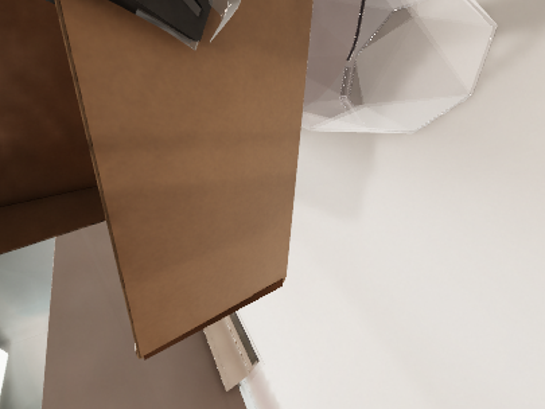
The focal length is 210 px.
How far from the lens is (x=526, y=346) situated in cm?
13.4

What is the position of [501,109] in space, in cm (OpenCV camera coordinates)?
(11.7, -5.0, 11.8)

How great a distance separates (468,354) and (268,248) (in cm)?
16.6

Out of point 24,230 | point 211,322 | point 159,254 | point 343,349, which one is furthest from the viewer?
point 343,349

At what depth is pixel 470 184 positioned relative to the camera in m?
0.134

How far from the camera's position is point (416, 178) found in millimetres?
154

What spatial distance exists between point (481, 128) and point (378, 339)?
7.17 inches

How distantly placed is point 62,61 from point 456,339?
0.344 m

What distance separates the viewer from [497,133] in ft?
0.397

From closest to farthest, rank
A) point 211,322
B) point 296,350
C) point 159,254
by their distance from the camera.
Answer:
1. point 159,254
2. point 211,322
3. point 296,350

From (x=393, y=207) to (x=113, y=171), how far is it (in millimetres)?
178

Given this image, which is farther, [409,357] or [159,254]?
[409,357]

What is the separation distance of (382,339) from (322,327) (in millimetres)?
74

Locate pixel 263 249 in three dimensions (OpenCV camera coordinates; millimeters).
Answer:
(-5, 17, 84)

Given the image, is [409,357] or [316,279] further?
[316,279]

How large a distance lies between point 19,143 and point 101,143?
0.579ft

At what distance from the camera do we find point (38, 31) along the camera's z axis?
0.409ft

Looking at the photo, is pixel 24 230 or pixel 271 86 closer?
pixel 271 86

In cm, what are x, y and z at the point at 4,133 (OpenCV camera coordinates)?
(-18.4, -4.9, 12.5)

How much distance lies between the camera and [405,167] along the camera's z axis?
15.7 centimetres

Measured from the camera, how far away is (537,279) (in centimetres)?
12.4

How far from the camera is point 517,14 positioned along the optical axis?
0.106m

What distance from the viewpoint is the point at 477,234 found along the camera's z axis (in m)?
0.138
